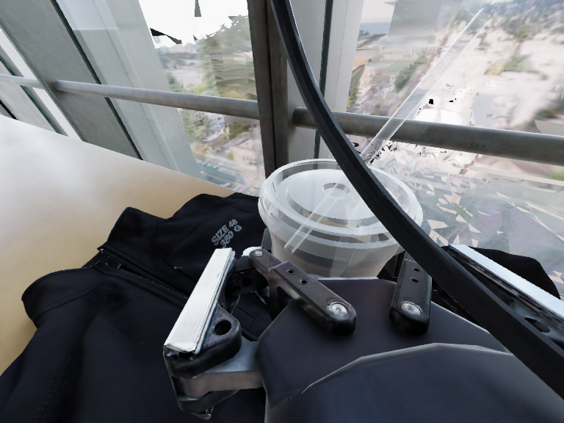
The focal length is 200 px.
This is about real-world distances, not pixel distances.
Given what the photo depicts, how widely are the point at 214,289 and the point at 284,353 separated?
36 mm

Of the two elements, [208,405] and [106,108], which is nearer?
[208,405]

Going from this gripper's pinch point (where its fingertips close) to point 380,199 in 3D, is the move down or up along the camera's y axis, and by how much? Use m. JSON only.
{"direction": "up", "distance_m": 0.021}

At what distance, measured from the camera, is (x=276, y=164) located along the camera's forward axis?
0.446 meters

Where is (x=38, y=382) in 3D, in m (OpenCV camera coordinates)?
(-0.225, 0.158, 0.183)

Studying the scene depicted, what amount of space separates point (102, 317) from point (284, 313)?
0.875 ft

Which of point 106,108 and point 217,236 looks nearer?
point 217,236

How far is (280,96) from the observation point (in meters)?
0.343

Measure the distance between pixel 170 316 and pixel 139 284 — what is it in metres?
0.063

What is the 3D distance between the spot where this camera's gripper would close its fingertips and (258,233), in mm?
191

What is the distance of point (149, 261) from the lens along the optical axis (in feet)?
1.003

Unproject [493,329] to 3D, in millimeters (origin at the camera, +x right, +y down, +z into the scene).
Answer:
(32, 18, 30)

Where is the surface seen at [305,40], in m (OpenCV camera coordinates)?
(0.039, -0.289, 0.334)

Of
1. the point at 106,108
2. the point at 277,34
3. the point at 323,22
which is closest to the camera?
the point at 277,34

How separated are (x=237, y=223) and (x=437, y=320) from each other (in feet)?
1.001

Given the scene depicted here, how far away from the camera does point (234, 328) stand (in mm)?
68

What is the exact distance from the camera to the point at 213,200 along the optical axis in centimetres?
38.5

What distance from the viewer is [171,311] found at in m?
0.244

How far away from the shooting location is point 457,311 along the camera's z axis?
0.106 m

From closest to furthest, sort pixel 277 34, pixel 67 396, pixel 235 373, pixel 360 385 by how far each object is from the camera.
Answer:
pixel 360 385, pixel 235 373, pixel 67 396, pixel 277 34

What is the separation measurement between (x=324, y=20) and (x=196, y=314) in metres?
0.513

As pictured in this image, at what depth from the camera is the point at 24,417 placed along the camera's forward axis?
166 millimetres

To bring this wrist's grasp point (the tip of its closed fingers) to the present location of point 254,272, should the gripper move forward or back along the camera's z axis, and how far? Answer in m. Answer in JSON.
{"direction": "back", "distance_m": 0.059}

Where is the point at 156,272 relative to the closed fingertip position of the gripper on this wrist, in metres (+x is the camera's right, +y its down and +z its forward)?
(-0.221, 0.074, 0.126)

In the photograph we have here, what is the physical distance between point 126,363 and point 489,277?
0.300m

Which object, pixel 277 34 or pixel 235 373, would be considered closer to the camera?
pixel 235 373

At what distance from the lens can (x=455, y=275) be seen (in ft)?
0.109
